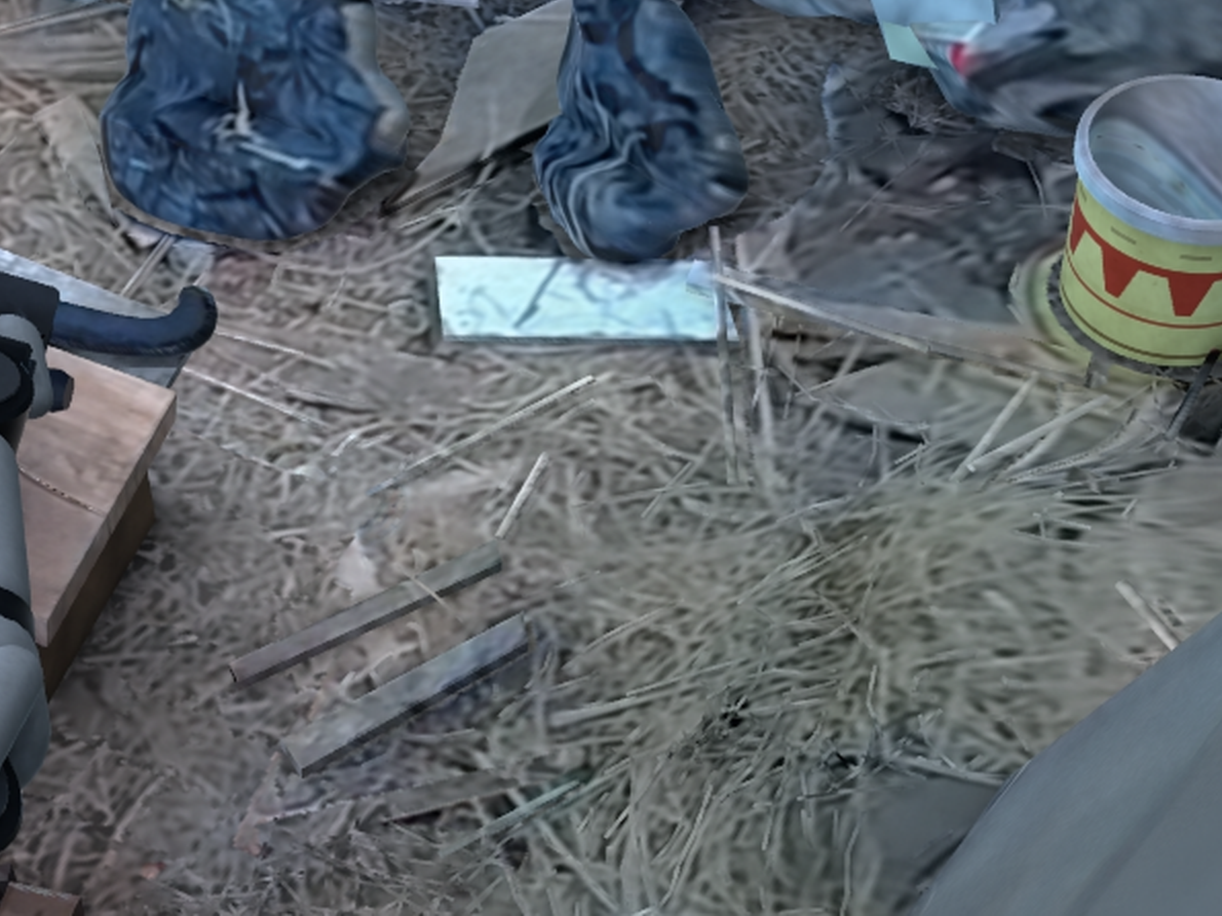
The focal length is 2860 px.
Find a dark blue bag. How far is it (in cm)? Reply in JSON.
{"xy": [631, 54], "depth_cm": 218.3}
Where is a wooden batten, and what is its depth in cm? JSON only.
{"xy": [389, 703], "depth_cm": 196.1}
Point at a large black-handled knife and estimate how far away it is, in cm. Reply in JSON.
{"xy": [140, 341], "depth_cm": 193.6}
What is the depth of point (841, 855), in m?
1.81
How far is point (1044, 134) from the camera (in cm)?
233.5
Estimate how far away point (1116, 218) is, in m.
2.09
